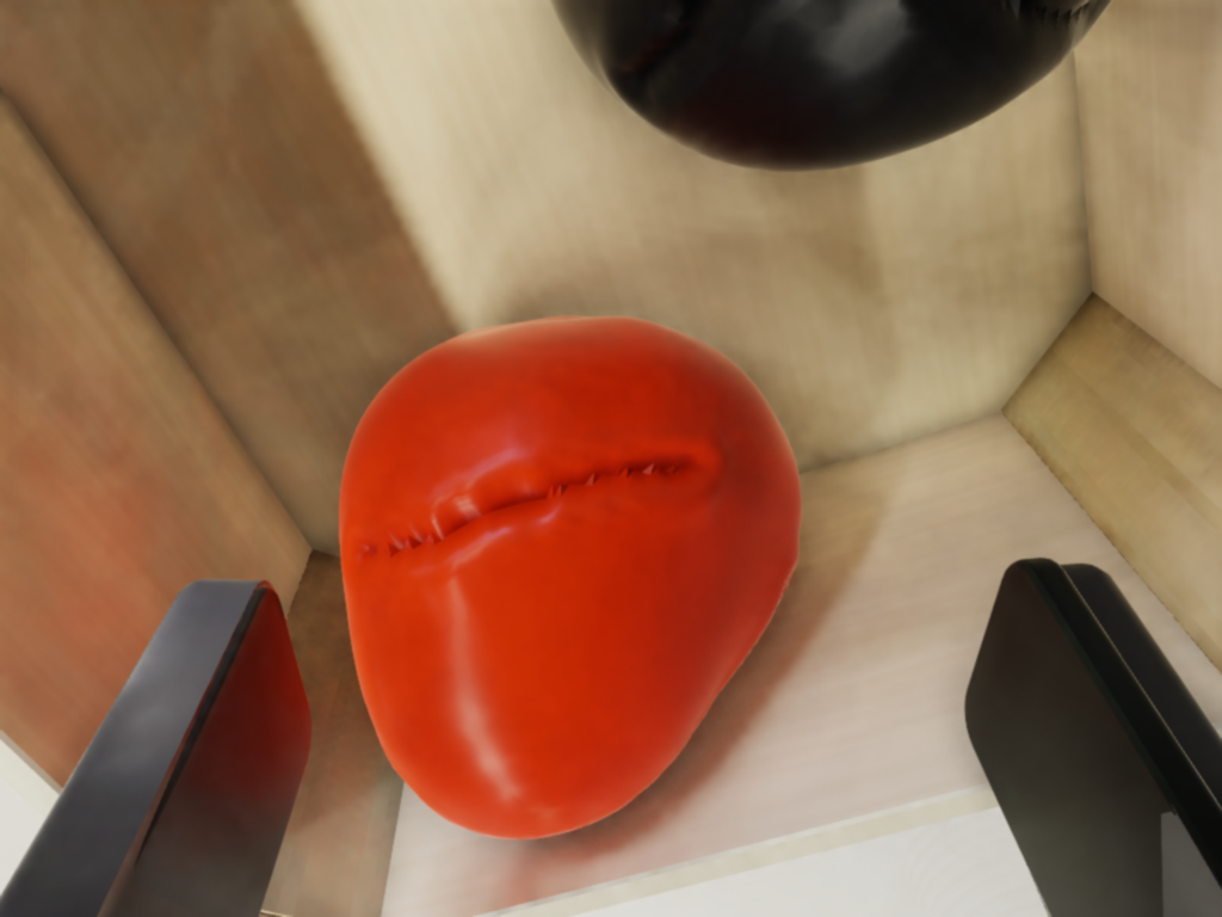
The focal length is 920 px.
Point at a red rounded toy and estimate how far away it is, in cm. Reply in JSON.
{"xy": [532, 492], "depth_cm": 8.4}
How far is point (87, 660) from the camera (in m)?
0.094
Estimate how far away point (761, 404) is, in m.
0.103
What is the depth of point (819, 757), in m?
0.102
